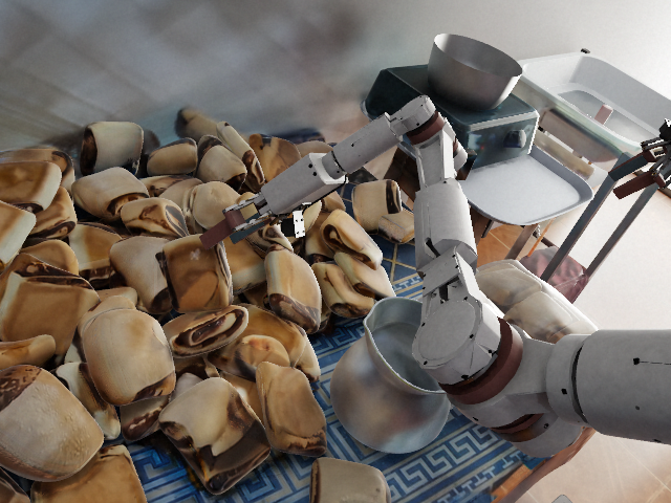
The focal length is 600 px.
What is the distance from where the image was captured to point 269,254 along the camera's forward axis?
0.900 meters

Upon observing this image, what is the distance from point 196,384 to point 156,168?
45.5 centimetres

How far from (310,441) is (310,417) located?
0.034 meters

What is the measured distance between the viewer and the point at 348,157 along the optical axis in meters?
0.720

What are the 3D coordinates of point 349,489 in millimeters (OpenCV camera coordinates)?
(17, 288, 720)

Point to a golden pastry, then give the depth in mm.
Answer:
[289, 389], 779 mm

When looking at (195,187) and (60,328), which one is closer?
(60,328)

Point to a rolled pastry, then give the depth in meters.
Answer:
(288, 282), 0.887 meters

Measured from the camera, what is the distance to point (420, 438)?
0.783 meters

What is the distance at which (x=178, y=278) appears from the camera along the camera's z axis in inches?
32.96

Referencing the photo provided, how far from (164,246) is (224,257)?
9.2 centimetres

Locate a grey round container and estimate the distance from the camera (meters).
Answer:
(488, 69), 1.417 meters

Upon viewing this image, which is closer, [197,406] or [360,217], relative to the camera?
[197,406]

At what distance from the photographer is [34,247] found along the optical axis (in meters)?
0.804

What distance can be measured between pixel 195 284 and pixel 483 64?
943 mm

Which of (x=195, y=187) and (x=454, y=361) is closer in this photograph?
(x=454, y=361)

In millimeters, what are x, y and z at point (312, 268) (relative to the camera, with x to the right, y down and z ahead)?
(-37, 29, 988)

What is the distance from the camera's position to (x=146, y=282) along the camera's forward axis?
845 millimetres

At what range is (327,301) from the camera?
0.956 metres

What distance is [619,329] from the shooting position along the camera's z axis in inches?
14.42

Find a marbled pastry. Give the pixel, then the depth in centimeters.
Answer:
(221,425), 72.8 centimeters
